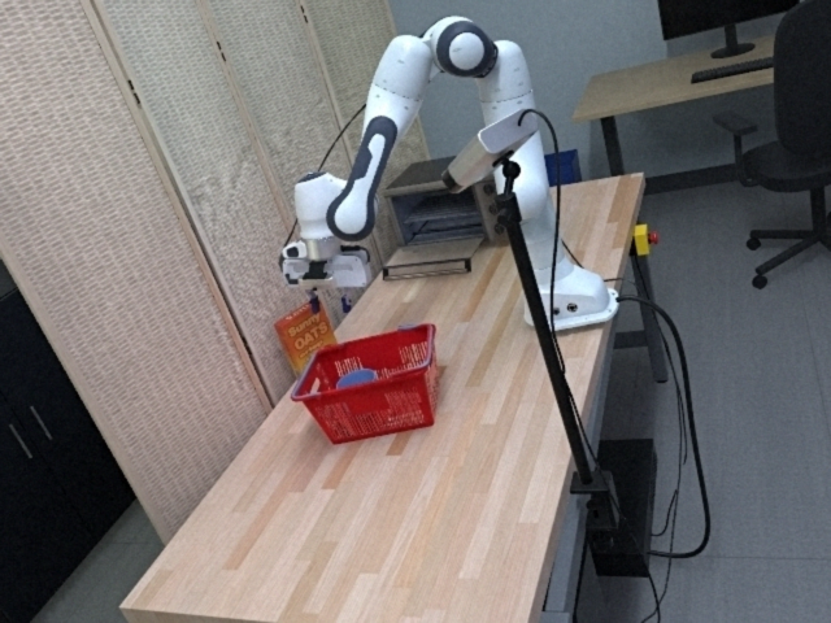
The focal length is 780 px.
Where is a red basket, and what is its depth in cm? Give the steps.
Location: (422, 396)
Edges: (292, 400), (438, 371)
Size in the image = sqrt((438 - 292)^2 + (400 - 371)^2) = 149 px
Actual size ≈ 31.8 cm
Depth = focal length * actual size / size in the image = 780 * 31.8 / 149 = 166.5 cm
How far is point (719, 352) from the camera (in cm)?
288.7
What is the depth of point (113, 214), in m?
1.551
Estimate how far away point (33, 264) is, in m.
1.430
